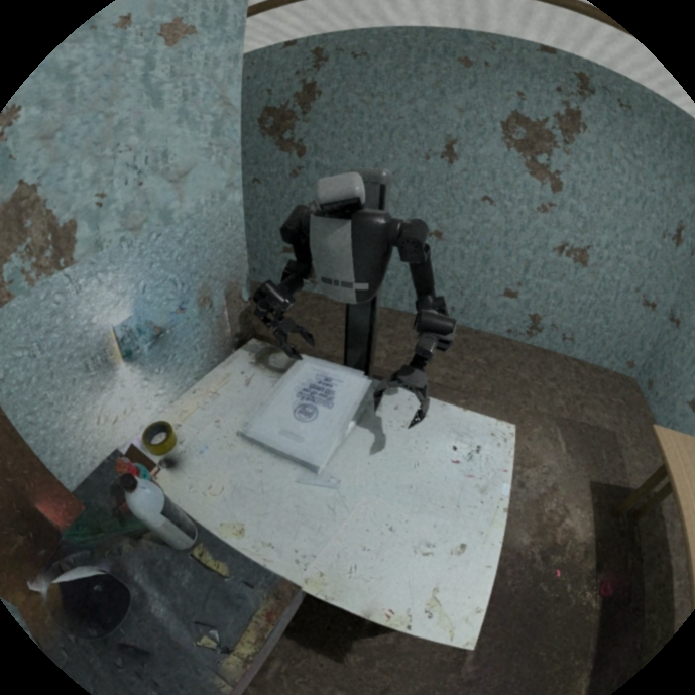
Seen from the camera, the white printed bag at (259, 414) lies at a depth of 0.92 meters.
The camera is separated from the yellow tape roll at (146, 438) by 0.79 meters.
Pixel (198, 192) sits 0.83 meters from the camera.
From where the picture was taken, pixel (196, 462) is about 0.78 meters away.
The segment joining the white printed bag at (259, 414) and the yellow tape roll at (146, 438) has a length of 0.41 meters.
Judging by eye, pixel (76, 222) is 0.48 meters from the camera.
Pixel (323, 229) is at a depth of 0.95 meters.
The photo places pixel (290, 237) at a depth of 1.06 meters.
